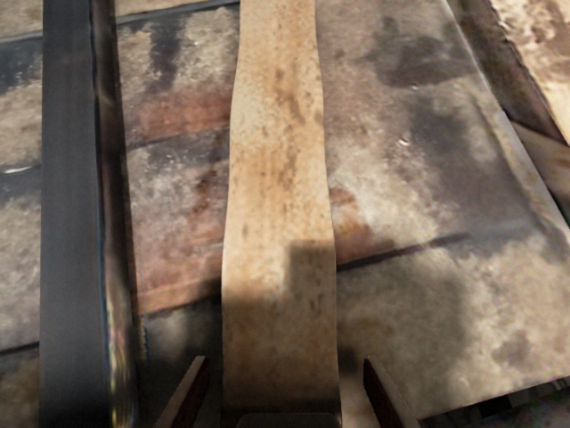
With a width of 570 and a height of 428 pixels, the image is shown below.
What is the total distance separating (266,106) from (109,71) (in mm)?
134

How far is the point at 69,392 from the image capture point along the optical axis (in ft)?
0.349

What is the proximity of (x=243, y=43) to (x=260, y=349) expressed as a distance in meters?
0.202

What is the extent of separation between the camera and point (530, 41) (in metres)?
0.153

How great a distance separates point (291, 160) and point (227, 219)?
54 millimetres

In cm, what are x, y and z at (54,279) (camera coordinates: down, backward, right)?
(3.7, -11.8, -13.1)

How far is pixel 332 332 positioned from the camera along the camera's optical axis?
0.113 metres

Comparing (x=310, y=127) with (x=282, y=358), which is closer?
(x=282, y=358)

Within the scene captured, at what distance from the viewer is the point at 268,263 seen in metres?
0.118

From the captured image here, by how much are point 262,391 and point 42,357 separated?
118 mm

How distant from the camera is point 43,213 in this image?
0.125 metres

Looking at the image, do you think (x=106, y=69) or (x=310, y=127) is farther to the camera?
(x=106, y=69)

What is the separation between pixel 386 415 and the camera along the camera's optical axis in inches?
3.54

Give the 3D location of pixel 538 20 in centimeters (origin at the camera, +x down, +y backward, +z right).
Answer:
(-14.5, -15.6, 19.1)

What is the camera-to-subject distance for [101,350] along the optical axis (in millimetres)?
110

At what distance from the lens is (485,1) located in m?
0.160

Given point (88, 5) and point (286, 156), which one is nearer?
point (286, 156)
